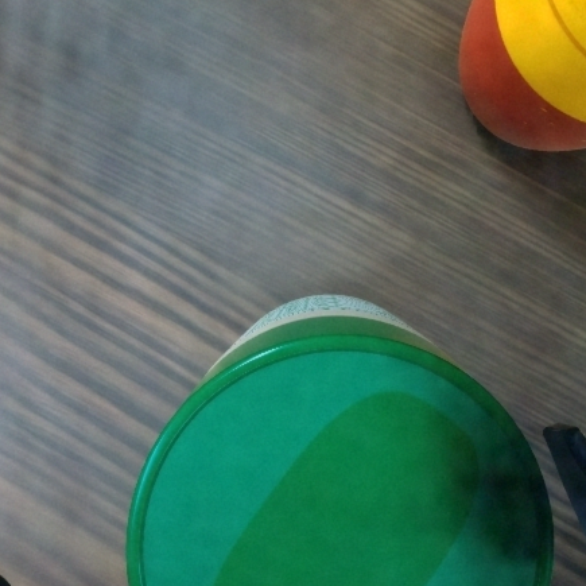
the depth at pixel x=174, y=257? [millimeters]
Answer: ~168 millimeters
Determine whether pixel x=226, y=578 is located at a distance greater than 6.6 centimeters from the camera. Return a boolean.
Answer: True
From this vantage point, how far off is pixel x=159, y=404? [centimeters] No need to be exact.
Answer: ~17 centimeters
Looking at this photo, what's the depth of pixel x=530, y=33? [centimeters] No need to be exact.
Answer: ~10 centimeters
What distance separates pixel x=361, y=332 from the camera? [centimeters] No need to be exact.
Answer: ~8 centimeters
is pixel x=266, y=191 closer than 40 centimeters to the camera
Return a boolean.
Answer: True
